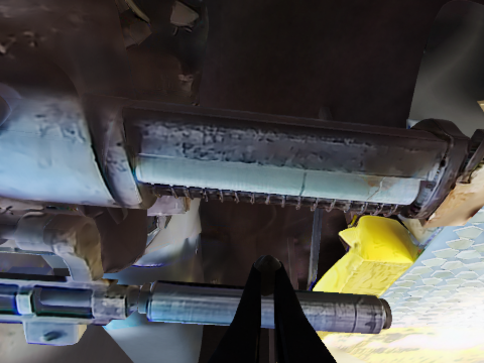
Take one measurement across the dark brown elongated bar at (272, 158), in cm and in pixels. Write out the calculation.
Real size: about 27.0 cm
Endpoints: (135, 150), (473, 171)
Size in pixels = sqrt((473 - 135)^2 + (171 - 150)^2) = 339 px
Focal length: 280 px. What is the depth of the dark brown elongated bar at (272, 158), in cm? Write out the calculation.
Depth = focal length * real size / size in pixels = 280 * 27.0 / 339 = 22.3 cm
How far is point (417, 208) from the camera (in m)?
0.248
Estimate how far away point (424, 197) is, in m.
0.241
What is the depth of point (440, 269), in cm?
72.1
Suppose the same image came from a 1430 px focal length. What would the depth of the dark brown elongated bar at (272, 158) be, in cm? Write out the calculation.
Depth = focal length * real size / size in pixels = 1430 * 27.0 / 339 = 113.9 cm
